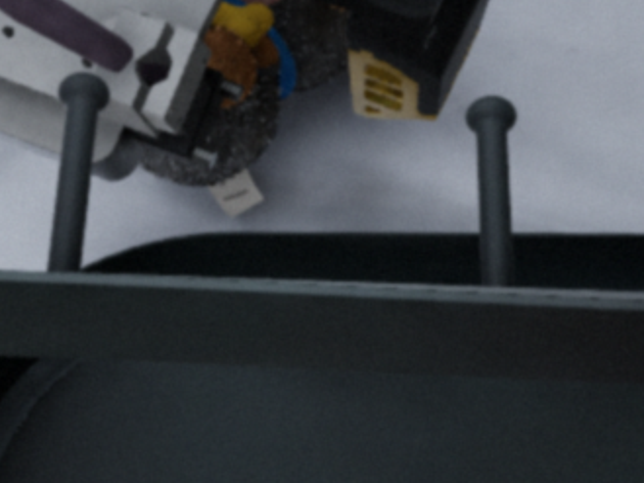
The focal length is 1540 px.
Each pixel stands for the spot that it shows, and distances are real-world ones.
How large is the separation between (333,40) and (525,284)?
3.62 inches

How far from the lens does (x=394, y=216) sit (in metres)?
0.464

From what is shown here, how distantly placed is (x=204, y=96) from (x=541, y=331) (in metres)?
0.140

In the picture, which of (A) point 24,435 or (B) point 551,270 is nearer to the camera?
(A) point 24,435

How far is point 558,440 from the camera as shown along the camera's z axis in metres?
0.422

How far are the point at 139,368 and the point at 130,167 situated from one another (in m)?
0.083

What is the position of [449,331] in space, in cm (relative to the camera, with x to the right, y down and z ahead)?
(1.9, 1.3, 22.9)

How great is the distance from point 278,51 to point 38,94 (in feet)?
0.349

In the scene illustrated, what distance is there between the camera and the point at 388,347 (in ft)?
0.767

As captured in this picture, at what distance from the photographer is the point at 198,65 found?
1.063ft

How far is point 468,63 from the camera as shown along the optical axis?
1.636ft

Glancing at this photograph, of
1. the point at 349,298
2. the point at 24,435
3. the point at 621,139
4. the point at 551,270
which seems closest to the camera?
the point at 349,298

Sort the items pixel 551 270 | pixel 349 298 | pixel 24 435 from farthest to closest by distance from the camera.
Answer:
pixel 551 270, pixel 24 435, pixel 349 298

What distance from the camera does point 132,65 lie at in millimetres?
316

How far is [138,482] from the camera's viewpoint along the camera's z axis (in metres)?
0.409

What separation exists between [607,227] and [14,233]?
0.178m

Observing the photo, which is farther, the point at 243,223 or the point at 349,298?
the point at 243,223

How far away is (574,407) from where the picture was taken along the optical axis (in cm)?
42.7

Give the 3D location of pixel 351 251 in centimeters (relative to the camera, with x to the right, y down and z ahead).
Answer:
(0.8, 0.3, 43.0)

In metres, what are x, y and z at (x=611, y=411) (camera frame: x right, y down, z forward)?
(0.081, 0.047, 0.427)

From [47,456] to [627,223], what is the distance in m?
0.186

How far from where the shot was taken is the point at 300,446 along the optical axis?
0.417 metres

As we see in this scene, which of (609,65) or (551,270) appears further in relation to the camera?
(609,65)
